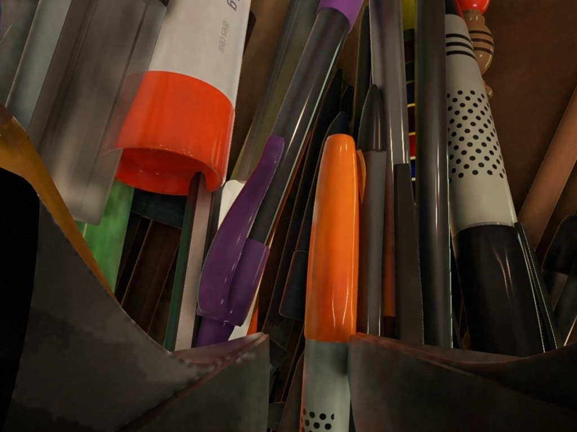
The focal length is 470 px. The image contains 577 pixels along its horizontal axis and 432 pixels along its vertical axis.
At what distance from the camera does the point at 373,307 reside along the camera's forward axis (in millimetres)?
115

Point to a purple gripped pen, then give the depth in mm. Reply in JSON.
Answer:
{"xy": [226, 289], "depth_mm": 90}

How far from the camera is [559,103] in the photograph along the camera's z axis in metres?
0.15

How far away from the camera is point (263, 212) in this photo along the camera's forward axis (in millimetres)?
99

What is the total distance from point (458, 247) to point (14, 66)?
4.40 inches

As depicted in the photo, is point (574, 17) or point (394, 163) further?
point (574, 17)

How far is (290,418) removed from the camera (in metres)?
0.13

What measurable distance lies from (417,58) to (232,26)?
59 millimetres

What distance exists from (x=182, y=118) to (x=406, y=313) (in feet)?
0.22

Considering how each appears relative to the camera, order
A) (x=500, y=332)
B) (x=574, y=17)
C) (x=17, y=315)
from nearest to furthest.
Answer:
(x=17, y=315) < (x=500, y=332) < (x=574, y=17)

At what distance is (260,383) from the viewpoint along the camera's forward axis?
82 mm

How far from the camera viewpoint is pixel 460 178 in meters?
0.13

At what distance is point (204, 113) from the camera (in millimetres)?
91

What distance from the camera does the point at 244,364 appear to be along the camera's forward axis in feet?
0.20

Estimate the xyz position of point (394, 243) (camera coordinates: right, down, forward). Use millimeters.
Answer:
(26, 7, 112)

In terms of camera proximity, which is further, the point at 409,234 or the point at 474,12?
the point at 474,12

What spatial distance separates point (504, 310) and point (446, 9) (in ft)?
0.32

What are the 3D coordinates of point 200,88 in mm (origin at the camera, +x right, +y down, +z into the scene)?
(-17, -25, 92)
